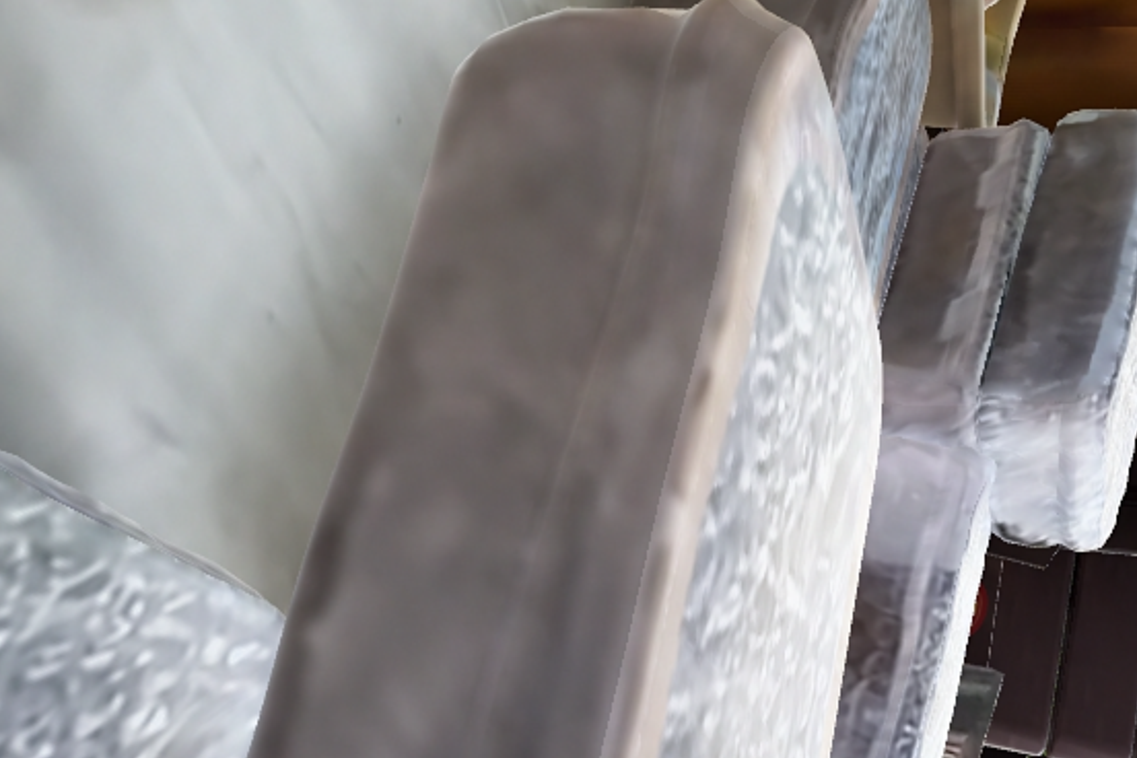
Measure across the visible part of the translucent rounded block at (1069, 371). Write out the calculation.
True size ≈ 16.0 cm
Endpoints: (1031, 547), (1127, 109)
Size in the image = √((1127 - 1031)² + (547 - 109)²) = 448 px
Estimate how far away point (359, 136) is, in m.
0.27
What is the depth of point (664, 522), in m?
0.11
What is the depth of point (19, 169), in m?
0.18
